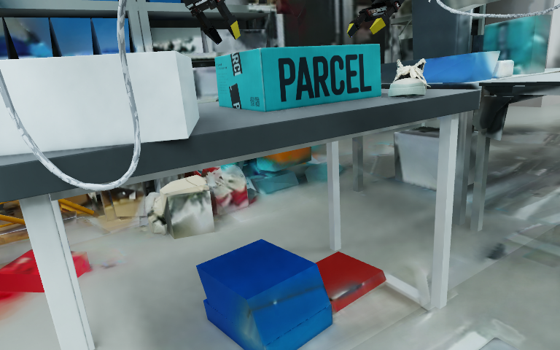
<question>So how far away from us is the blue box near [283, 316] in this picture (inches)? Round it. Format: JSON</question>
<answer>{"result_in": 45}</answer>
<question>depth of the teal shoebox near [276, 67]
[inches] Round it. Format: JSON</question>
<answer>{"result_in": 36}</answer>
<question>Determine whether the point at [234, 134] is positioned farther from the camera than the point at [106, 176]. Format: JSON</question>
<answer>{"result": true}</answer>
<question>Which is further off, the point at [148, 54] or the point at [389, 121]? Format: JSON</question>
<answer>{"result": "point at [389, 121]"}</answer>
